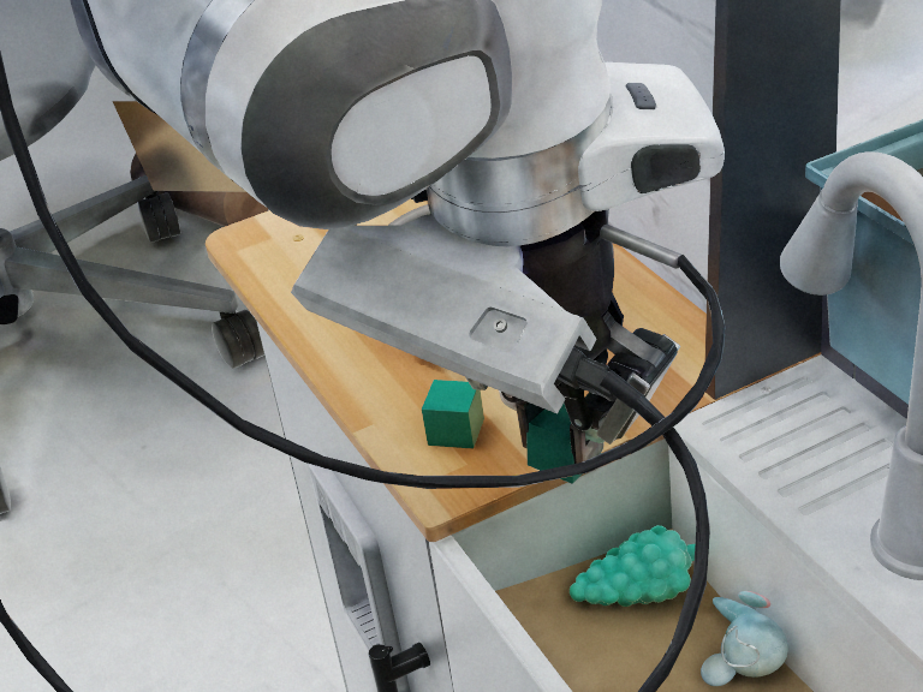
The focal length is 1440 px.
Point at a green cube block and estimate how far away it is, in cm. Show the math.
Pixel: (458, 415)
Edges: (450, 446), (455, 381)
Span in pixels = sqrt((455 - 450)^2 + (446 - 381)^2) = 65 px
Actual span: about 4.0 cm
Depth = focal length * actual span / span in pixels = 1440 * 4.0 / 65 = 88.6 cm
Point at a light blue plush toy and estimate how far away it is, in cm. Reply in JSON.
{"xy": [750, 630], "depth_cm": 83.3}
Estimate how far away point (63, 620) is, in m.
1.610
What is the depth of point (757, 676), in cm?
84.4
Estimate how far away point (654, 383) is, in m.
0.672
